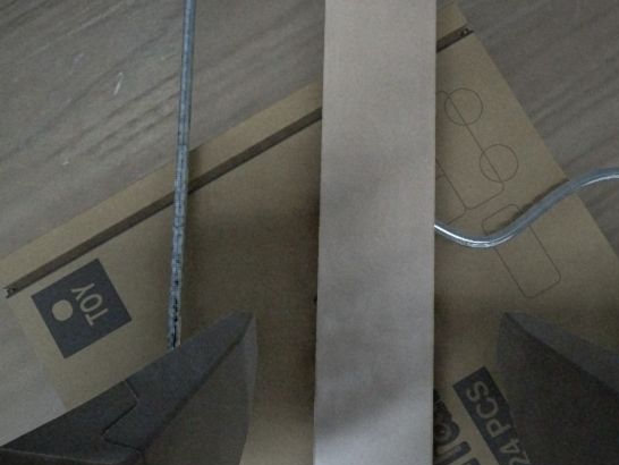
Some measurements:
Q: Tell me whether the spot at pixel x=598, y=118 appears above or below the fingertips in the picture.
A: The spot at pixel x=598, y=118 appears above the fingertips in the picture.
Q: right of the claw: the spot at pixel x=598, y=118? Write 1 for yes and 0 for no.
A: 1
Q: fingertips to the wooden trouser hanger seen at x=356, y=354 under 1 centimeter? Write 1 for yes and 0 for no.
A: 0
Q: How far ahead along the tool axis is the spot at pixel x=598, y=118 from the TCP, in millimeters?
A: That'd be 129 millimeters.
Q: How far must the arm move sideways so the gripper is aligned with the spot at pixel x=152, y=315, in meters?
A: 0.055 meters to the left, more or less.
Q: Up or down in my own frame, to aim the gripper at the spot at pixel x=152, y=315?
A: It's down.
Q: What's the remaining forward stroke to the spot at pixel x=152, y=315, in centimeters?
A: Roughly 3.6 centimeters.
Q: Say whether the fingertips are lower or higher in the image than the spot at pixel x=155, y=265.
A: In the image, the fingertips appear lower than the spot at pixel x=155, y=265.
